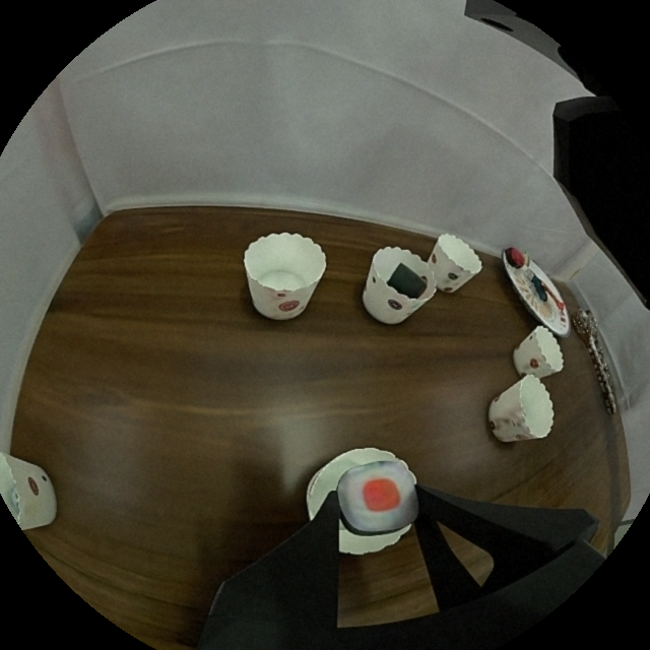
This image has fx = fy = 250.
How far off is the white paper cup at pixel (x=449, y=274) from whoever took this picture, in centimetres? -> Around 24.8 centimetres.
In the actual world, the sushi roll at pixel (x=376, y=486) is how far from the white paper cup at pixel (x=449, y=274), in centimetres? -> Around 23.0 centimetres.
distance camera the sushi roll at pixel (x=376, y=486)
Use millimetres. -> Around 89 millimetres.
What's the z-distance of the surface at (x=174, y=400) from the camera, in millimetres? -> Around 150 millimetres.
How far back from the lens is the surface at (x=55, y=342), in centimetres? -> Around 13.6 centimetres.
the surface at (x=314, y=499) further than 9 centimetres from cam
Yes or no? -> Yes.
